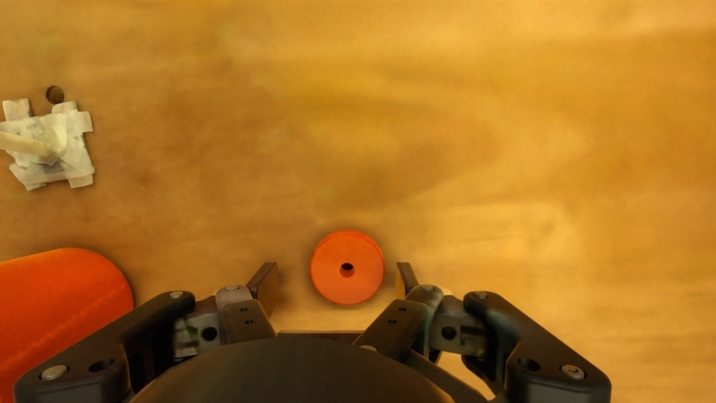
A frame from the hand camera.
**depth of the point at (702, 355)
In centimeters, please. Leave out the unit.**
20.2

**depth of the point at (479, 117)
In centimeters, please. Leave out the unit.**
18.2

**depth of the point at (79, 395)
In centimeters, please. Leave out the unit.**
8.7

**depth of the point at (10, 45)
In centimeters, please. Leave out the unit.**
18.0

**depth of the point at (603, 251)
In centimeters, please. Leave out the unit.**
19.3

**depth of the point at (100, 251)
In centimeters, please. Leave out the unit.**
19.7

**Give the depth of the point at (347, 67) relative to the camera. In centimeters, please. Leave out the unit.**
17.9

